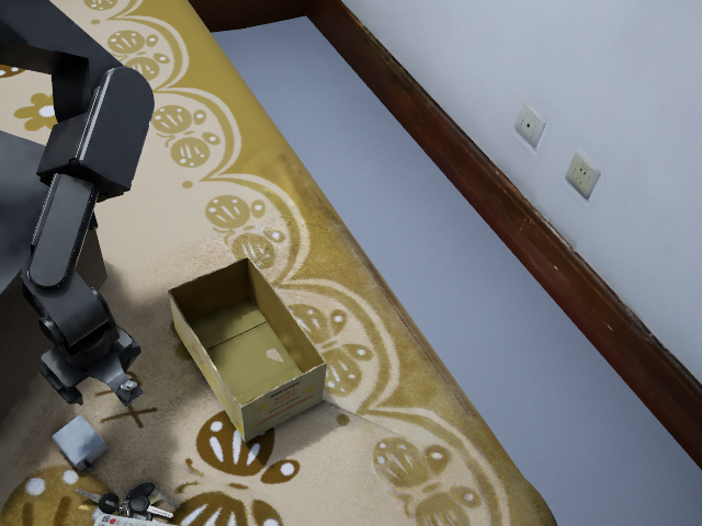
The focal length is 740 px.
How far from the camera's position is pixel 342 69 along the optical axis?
8.868 ft

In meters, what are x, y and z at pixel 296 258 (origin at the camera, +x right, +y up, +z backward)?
(-0.102, 0.009, -1.386)

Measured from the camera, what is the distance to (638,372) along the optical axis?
1881mm

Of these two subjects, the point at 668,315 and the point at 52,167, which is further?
the point at 668,315

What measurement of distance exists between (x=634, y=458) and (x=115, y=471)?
4.146 feet

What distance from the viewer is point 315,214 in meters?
1.452

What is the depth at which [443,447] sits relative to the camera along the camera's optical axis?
3.854 feet

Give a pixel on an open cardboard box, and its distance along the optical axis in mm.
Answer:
[223, 322], 1258 mm

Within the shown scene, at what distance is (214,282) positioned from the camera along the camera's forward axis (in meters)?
1.213

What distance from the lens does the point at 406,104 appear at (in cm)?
246.0

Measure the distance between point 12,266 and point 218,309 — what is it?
0.363 metres

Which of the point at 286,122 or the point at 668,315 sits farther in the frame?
the point at 286,122

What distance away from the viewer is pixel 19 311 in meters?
1.029

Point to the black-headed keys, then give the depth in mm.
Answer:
(134, 504), 1052 mm

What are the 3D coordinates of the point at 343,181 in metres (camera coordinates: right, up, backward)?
(-0.022, 0.255, -2.313)

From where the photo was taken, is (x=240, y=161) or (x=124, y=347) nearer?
(x=124, y=347)

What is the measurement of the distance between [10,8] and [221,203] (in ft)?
2.019

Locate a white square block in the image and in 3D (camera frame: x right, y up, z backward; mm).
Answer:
(82,452), at (-392, -276, -1081)

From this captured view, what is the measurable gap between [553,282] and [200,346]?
1250 mm

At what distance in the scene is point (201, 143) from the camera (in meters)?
1.546
